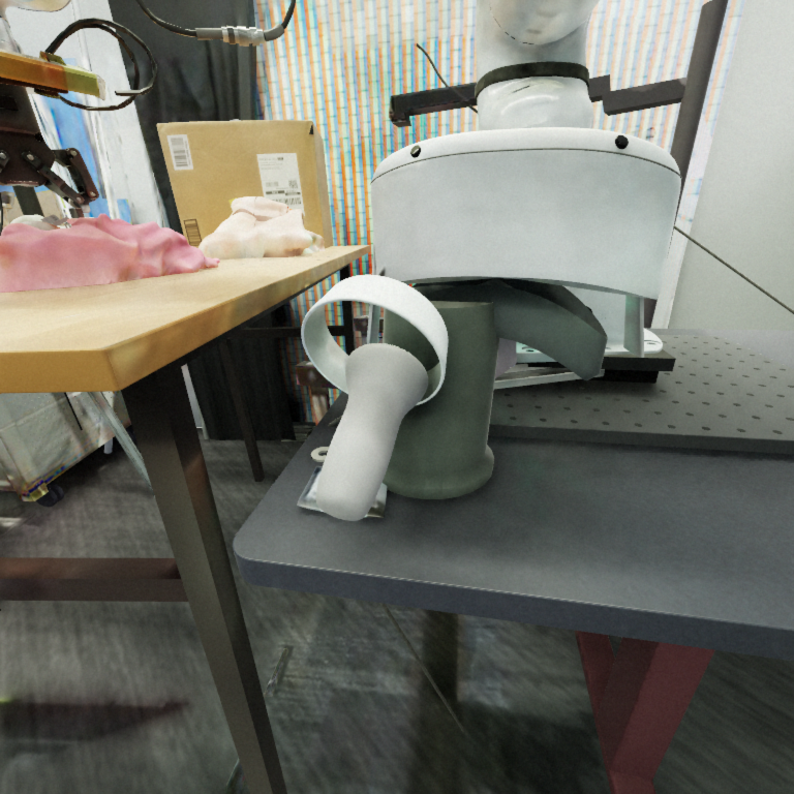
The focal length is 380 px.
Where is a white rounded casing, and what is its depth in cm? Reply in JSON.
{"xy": [599, 185], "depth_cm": 18.5}
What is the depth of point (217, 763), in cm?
73.4
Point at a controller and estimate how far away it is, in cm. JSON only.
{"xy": [380, 383], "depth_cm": 20.1}
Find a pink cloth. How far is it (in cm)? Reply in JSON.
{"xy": [164, 252], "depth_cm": 50.2}
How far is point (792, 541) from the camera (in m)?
0.226
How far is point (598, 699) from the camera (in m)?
0.778
